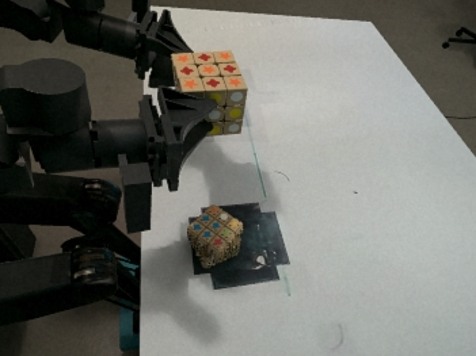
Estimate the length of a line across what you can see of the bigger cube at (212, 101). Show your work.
True size ≈ 12.3 cm
Edge pixels: (207, 51), (216, 135)
Size in pixels = √((216 - 207)² + (135 - 51)²) = 84 px
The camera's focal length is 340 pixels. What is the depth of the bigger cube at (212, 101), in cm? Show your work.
Distance from the camera = focal length · true size / size in pixels = 340 · 12.3 / 84 = 49.8 cm
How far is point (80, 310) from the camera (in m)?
1.151
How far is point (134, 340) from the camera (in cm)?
108.8
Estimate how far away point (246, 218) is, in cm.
60.2
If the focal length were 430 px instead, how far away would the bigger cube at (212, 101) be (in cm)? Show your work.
Distance from the camera = focal length · true size / size in pixels = 430 · 12.3 / 84 = 63.0 cm
